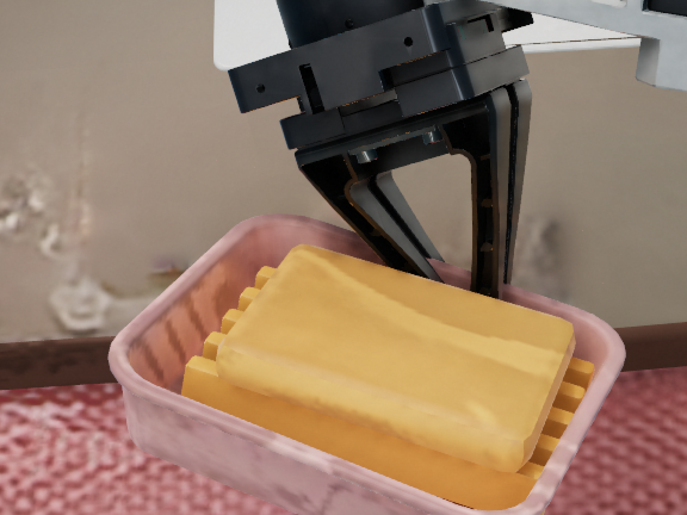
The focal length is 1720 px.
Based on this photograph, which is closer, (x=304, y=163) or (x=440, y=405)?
(x=440, y=405)

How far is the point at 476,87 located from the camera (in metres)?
0.46

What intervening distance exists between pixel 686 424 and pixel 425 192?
0.16m

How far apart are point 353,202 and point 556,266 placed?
304mm

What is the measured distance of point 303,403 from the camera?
45.8 centimetres

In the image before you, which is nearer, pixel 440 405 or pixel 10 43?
pixel 440 405

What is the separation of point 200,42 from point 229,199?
0.10 m

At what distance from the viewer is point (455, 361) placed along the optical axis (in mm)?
467

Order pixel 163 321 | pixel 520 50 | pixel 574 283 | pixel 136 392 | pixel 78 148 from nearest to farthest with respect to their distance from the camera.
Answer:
1. pixel 136 392
2. pixel 163 321
3. pixel 520 50
4. pixel 574 283
5. pixel 78 148

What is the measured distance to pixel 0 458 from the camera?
789 mm

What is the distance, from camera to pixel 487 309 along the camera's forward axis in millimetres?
491

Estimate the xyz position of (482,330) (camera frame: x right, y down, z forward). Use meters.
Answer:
(0.039, 0.021, 0.482)

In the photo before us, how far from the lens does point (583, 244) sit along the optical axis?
796 millimetres

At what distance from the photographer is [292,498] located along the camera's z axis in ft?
1.47

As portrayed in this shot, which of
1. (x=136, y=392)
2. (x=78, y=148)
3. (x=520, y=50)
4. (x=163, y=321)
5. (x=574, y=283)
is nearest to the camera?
(x=136, y=392)

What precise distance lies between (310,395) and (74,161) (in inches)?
16.12

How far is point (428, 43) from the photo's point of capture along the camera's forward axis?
0.45m

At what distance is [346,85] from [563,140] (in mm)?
374

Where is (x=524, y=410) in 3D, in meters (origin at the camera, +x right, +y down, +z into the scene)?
(0.048, 0.040, 0.452)

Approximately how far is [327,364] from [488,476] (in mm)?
52

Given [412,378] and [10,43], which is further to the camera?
[10,43]

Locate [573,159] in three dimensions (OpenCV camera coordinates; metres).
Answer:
(0.109, -0.047, 0.817)

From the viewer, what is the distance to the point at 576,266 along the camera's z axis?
2.593 feet
